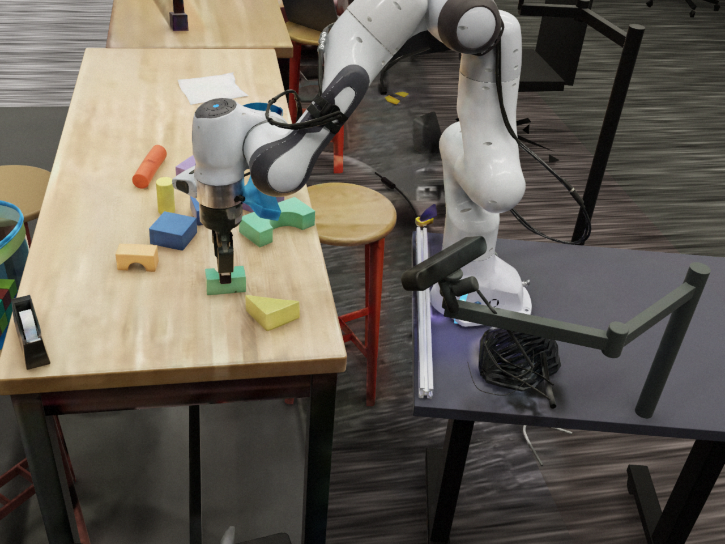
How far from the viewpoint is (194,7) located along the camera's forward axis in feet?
9.486

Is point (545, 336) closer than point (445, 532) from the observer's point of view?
Yes

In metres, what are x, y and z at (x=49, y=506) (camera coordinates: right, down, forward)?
(-0.608, 0.456, 1.548)

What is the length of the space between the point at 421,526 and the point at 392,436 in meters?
0.355

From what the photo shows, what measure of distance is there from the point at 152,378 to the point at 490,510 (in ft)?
4.475

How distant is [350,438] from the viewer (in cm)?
258.7

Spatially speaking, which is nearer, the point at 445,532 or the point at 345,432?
the point at 445,532

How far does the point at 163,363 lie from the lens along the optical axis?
54.61 inches

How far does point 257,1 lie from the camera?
300.0 centimetres

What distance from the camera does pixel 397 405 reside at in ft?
8.935

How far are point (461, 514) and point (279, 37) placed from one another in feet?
5.457

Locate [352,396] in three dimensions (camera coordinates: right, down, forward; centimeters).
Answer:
(-3.6, 42.8, 274.4)

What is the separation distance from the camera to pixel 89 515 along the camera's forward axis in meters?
2.282

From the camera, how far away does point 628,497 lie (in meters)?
2.468

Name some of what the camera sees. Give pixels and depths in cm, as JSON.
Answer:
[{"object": "orange arch block", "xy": [141, 251], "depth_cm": 158.4}, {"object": "stool", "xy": [356, 226], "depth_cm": 235.8}, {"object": "white rectangular sheet", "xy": [228, 86], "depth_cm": 235.3}, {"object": "black tape dispenser", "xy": [25, 336], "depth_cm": 132.9}, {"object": "yellow triangle block", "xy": [272, 310], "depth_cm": 146.2}, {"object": "blue solid block", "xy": [175, 229], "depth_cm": 165.8}]

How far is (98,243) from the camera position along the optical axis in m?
1.664

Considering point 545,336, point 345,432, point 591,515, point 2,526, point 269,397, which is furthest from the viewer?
point 345,432

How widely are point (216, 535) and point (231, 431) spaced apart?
0.394 meters
